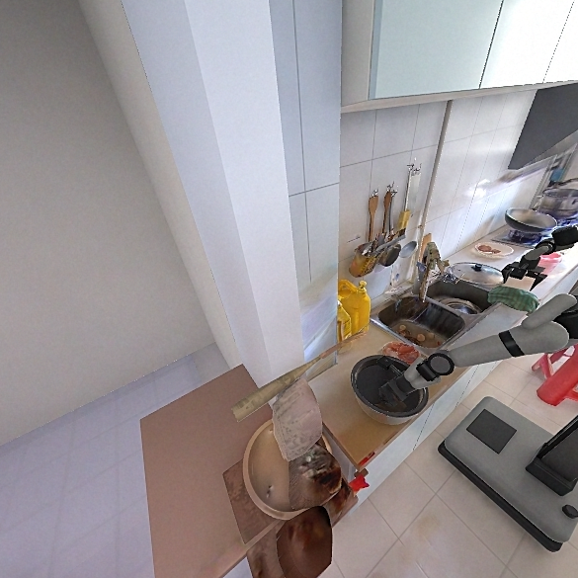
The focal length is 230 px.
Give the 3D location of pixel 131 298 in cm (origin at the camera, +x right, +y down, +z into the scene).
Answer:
(-123.8, 9.6, 173.7)

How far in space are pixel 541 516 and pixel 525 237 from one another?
170.6cm

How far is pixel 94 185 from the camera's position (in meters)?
1.387

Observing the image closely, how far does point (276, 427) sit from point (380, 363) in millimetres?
416

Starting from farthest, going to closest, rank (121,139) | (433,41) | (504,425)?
(121,139) → (504,425) → (433,41)

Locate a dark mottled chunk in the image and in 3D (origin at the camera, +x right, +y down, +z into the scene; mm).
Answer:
[315, 465], at (73, 555, 694)

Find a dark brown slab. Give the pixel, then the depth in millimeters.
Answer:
(298, 564), 545 millimeters

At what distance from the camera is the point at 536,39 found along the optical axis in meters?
0.761

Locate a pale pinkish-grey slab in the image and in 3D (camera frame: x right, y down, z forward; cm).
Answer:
[305, 432], at (4.0, 42.0, 64.9)

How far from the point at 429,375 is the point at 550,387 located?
1.541m

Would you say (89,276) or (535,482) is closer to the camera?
(535,482)

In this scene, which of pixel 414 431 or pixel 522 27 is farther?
pixel 414 431

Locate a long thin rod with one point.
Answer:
(284,381)

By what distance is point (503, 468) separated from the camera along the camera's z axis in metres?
1.122

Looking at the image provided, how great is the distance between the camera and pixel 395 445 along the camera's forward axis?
3.197 feet

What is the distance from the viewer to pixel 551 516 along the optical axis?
3.196ft

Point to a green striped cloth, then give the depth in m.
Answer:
(524, 299), 1.258 m

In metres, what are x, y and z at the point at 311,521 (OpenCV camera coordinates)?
(0.054, 0.641, 0.604)

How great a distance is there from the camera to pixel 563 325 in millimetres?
532

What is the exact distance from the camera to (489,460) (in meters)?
1.152

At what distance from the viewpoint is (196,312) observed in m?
2.088

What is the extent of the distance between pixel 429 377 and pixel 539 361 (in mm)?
1724
